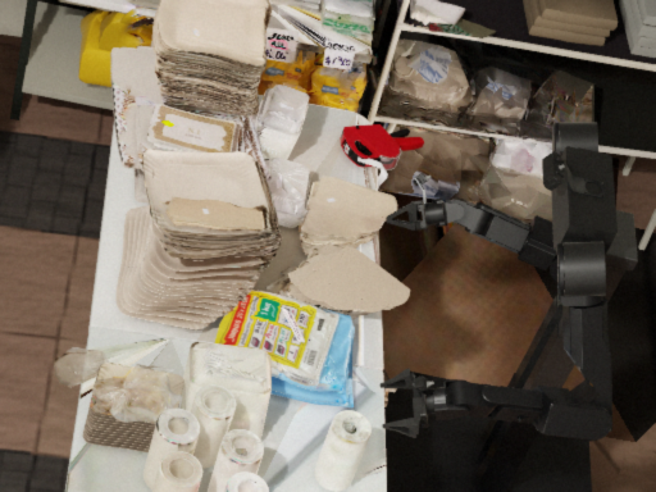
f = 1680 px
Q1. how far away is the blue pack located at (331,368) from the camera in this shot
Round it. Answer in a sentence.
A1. Its depth is about 404 cm.

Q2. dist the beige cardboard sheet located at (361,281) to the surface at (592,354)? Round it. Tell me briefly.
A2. Close to 69 cm.

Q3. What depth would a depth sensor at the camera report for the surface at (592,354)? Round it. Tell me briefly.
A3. Depth: 380 cm.

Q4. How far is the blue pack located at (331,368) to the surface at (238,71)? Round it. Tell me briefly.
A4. Roughly 83 cm.

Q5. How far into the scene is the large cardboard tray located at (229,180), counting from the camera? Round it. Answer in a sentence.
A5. The large cardboard tray located at (229,180) sits about 412 cm away.

